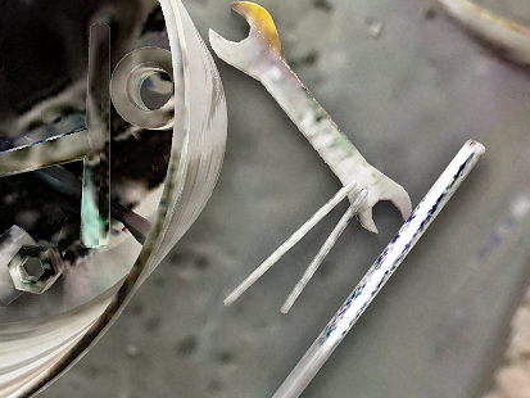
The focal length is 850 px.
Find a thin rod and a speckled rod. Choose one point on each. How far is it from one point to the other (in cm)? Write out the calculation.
Thin rod: pixel (326, 244), depth ~ 28.0 cm
Speckled rod: pixel (385, 267), depth ~ 26.9 cm
Offset across the image ~ 1.8 cm
Depth offset = 28.0 - 26.9 = 1.1 cm
Total distance = sqrt(offset across the image**2 + depth offset**2) = sqrt(1.8**2 + 1.1**2) = 2.1 cm
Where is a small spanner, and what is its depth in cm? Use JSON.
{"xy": [244, 54], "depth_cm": 28.6}
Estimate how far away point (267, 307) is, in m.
0.287
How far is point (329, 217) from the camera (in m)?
0.285
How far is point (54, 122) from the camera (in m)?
0.227
